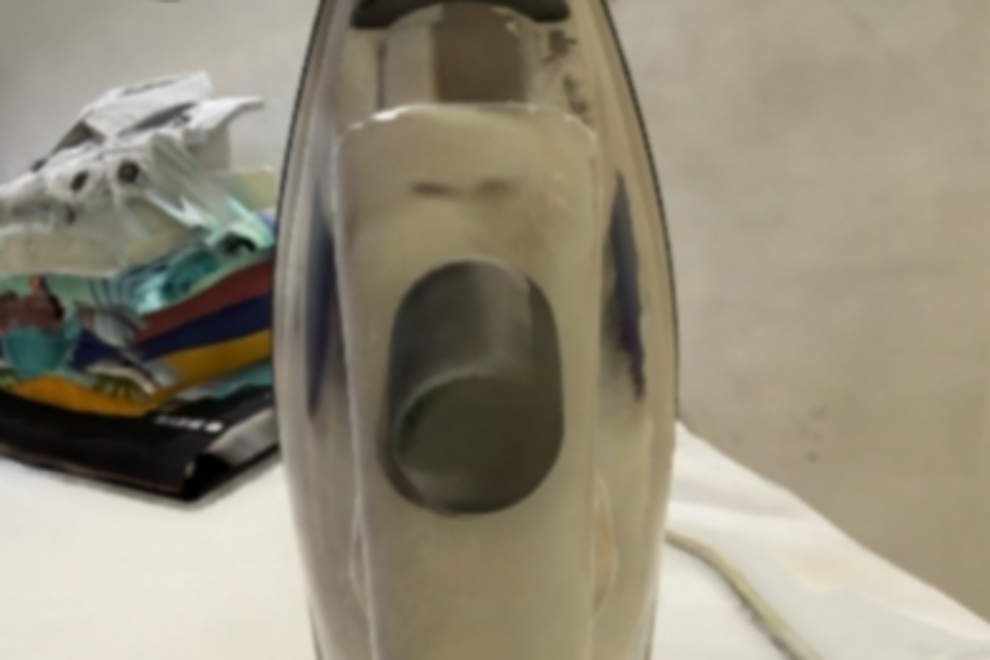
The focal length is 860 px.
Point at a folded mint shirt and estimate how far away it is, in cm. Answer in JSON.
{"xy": [149, 290], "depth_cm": 46.4}
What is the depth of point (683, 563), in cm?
33.7
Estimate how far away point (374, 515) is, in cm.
8.3
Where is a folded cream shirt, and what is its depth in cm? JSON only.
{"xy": [112, 240], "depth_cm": 47.4}
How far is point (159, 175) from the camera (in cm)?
48.6
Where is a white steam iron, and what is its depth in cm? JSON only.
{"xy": [525, 547], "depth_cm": 7.8}
